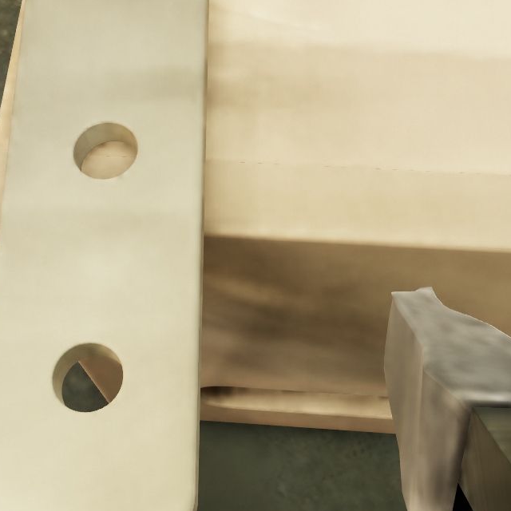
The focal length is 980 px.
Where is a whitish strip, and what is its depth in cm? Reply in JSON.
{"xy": [56, 254], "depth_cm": 14.3}
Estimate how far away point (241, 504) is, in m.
0.261
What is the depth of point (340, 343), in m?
0.196
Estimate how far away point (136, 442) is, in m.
0.132
